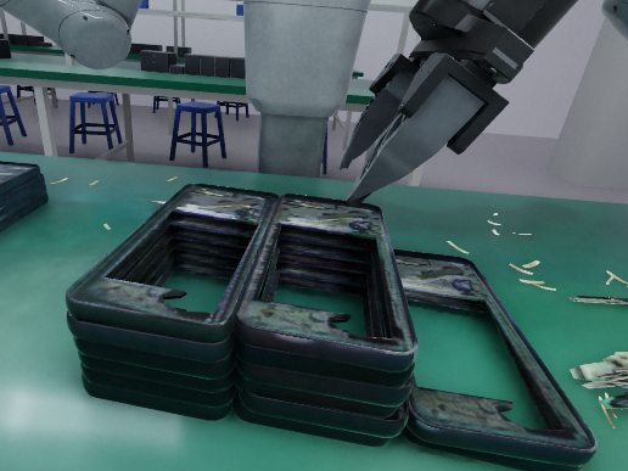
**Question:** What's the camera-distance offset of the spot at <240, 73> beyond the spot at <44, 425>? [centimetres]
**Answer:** Around 174.7 centimeters

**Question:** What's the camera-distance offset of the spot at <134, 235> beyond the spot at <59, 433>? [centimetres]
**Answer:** Around 5.7 centimeters

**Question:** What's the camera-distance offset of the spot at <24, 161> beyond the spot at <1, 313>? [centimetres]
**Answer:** Around 24.4 centimeters

